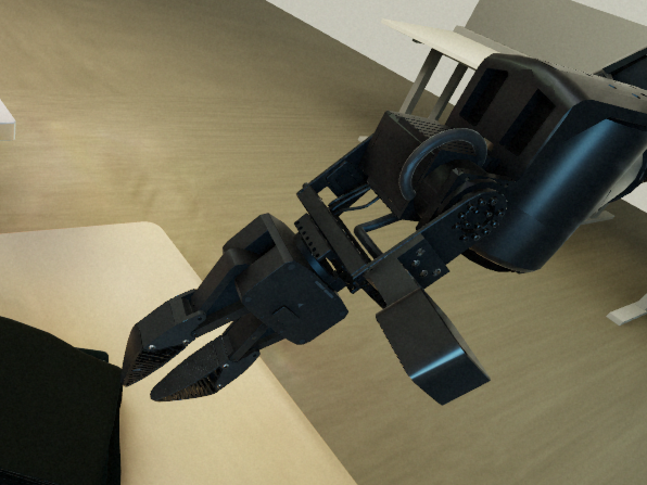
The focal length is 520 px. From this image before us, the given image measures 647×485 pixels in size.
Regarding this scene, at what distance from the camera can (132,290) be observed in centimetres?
65.0

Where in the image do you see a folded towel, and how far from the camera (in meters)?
(10, 384), 0.395 meters

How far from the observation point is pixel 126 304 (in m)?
0.623

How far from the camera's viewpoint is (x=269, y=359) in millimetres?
1711

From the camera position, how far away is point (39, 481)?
36.5cm

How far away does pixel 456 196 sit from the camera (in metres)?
0.314

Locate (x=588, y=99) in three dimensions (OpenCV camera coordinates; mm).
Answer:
(129, -71, 324)

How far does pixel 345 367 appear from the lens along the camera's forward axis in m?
1.842

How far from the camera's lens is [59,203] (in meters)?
1.932

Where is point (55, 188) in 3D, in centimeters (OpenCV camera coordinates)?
(-114.2, -23.4, 200.9)

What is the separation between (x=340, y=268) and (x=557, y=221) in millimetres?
135

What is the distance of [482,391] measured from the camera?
2.052 m

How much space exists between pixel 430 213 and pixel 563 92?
9.0cm
